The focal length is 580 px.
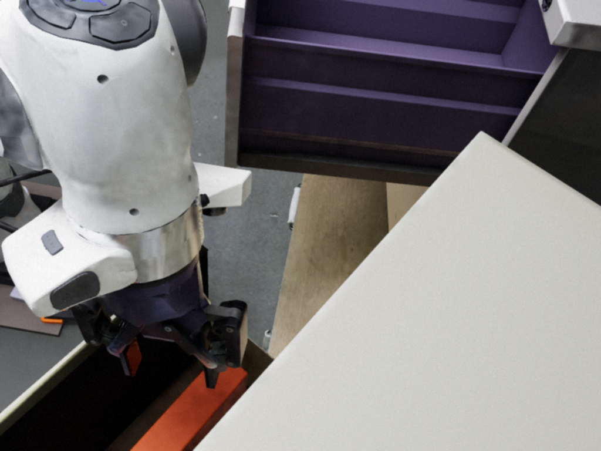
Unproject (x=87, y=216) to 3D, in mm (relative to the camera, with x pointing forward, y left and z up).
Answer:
(352, 129, 5)

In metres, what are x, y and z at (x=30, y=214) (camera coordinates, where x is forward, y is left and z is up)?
(1.041, 0.482, 0.020)

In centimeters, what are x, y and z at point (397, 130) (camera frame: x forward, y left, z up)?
(72.0, -11.9, 11.7)

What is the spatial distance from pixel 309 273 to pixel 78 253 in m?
0.798

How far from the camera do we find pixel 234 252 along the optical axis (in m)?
2.166

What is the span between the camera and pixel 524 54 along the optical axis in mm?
909

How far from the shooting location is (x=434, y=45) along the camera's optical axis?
99.1cm

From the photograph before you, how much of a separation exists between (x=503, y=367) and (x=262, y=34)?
812 millimetres

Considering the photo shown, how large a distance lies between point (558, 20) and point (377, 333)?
44.9cm

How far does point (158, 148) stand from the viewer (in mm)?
327

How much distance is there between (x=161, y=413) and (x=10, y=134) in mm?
586

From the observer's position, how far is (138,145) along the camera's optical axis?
1.041ft

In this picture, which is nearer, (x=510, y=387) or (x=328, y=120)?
(x=510, y=387)

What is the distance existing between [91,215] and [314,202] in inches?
35.49

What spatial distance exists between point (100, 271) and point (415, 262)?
0.202m

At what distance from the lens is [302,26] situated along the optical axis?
97.0cm

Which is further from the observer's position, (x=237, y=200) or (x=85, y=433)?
(x=85, y=433)

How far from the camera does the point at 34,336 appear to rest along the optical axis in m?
1.029

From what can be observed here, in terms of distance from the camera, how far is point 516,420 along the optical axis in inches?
9.31

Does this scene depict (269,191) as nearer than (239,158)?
No

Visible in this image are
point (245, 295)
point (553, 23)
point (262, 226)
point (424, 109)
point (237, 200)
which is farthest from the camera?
point (262, 226)

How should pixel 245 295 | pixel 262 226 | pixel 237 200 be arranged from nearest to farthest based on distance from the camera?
pixel 237 200 → pixel 245 295 → pixel 262 226

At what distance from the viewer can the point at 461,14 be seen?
3.084ft
